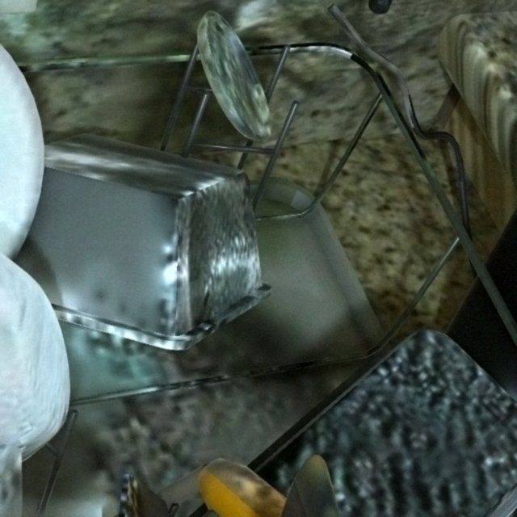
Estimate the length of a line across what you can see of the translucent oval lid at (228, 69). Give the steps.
Actual size ≈ 7.4 cm
Edges: (204, 14), (260, 141)
Apparent size = sqrt((260 - 204)^2 + (141 - 14)^2) = 139 px
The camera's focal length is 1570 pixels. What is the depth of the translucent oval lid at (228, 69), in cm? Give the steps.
Depth = focal length * actual size / apparent size = 1570 * 7.4 / 139 = 83.6 cm
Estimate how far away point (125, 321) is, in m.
0.78
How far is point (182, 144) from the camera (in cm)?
103.3
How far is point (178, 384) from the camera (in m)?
0.91
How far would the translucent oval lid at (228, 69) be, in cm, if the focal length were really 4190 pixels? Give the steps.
Depth = focal length * actual size / apparent size = 4190 * 7.4 / 139 = 223.1 cm
